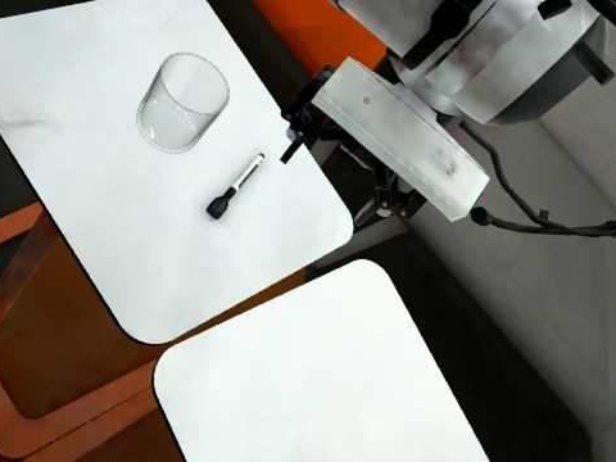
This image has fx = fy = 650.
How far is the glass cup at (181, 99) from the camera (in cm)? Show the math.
Actual size ≈ 11.5 cm
Opposite edges: (147, 142), (211, 62)
Size in pixels = √((211 − 147)² + (142 − 62)²) = 102 px
Depth = focal length × actual size / size in pixels = 650 × 11.5 / 102 = 73.3 cm
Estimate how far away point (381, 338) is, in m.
0.80
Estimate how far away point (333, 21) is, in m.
1.33
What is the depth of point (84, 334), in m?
1.25
